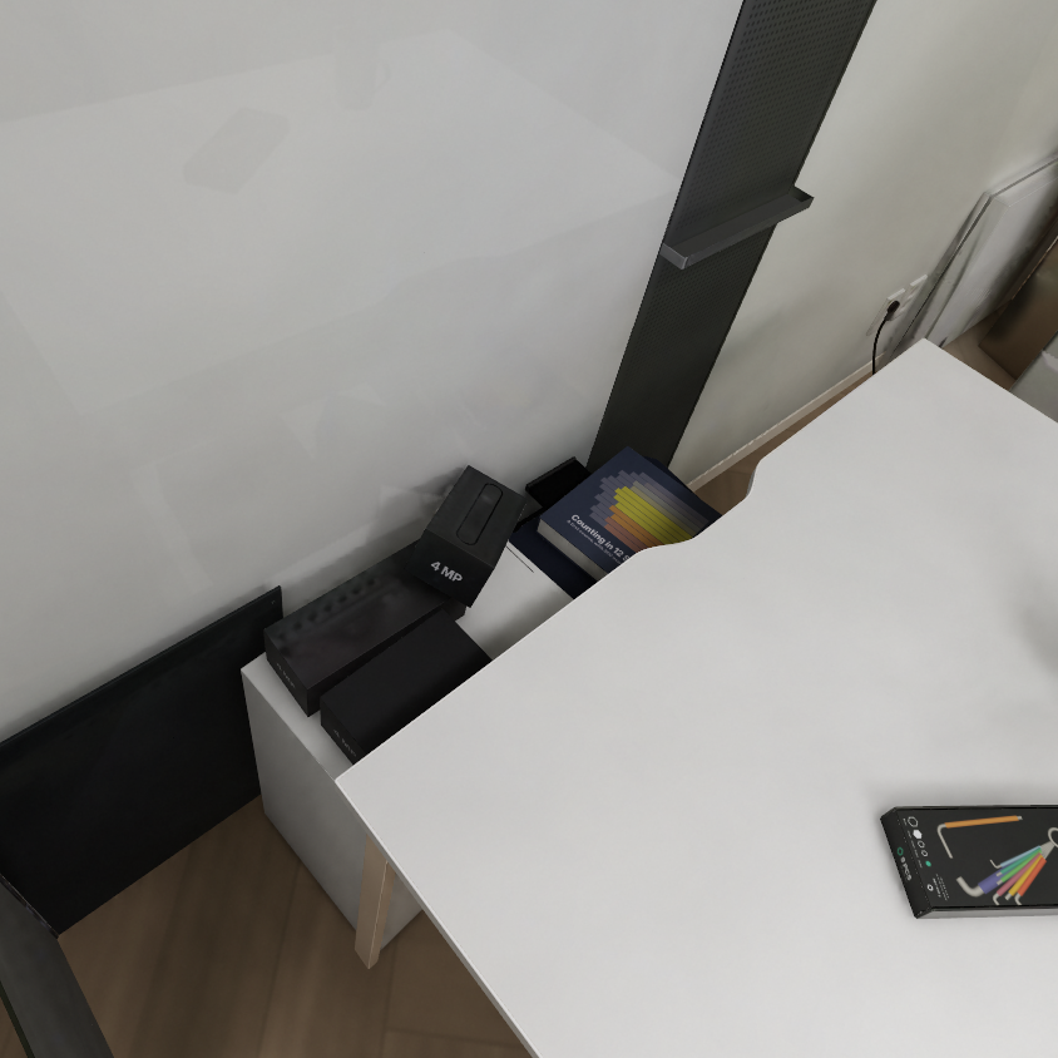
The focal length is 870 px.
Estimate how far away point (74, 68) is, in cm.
56.5
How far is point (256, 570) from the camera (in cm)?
109.8
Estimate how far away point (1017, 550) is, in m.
1.169
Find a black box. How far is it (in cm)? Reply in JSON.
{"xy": [470, 540], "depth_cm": 111.8}
